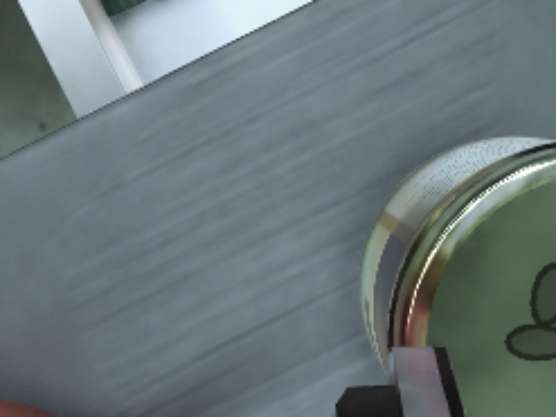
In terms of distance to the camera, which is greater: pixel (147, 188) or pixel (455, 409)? pixel (147, 188)
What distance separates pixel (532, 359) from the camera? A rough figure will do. 10 inches
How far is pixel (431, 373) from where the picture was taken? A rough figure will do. 6 inches
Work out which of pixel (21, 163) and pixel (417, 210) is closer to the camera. pixel (417, 210)
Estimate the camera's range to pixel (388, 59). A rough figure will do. 13 inches
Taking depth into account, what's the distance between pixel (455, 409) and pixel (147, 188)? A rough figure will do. 8 inches
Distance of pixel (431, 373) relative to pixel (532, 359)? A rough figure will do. 4 inches
